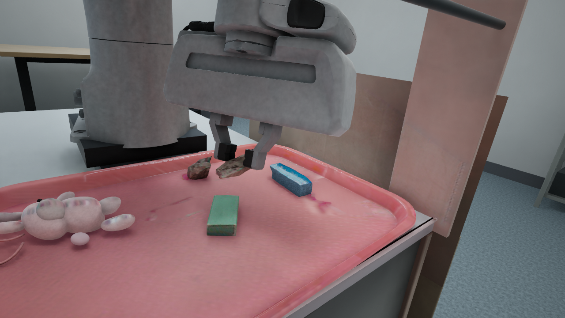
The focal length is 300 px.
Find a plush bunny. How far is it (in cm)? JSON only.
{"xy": [45, 214], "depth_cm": 26.0}
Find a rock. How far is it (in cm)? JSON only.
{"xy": [202, 166], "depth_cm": 41.2}
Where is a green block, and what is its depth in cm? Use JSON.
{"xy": [217, 220], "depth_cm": 30.5}
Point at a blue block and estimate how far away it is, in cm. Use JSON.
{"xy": [282, 171], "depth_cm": 42.1}
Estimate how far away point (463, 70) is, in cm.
33.3
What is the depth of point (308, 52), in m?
0.25
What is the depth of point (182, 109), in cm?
48.9
